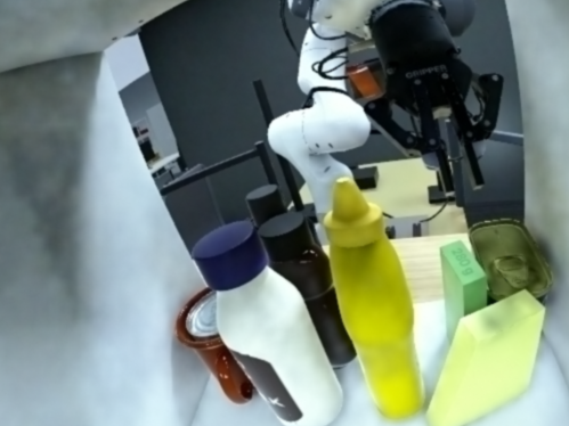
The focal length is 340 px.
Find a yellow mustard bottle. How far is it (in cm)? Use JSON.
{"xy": [396, 393], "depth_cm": 22.2}
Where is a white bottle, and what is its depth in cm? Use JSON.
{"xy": [287, 349], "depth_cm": 19.8}
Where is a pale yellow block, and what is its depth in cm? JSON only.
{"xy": [506, 347], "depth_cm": 18.2}
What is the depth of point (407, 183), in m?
1.28
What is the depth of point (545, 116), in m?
0.19
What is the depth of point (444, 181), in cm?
26.3
